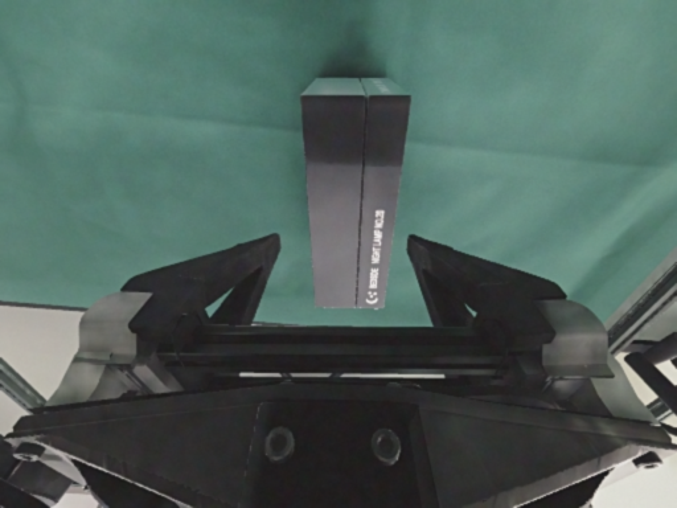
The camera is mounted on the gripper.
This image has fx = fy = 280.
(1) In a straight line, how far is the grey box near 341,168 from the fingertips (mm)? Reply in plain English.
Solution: The distance separating the grey box near 341,168 from the fingertips is 37 mm.
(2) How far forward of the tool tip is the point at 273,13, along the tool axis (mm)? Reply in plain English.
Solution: The fingertips would draw level with the point at 273,13 after a forward move of 108 mm.
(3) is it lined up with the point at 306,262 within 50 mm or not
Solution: No
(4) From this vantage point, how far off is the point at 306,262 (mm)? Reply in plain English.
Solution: The estimated depth of the point at 306,262 from the camera is 302 mm.
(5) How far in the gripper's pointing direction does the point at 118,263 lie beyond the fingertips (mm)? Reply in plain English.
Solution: Along the gripper's pointing direction, the point at 118,263 lies ahead of the fingertips by 101 mm.
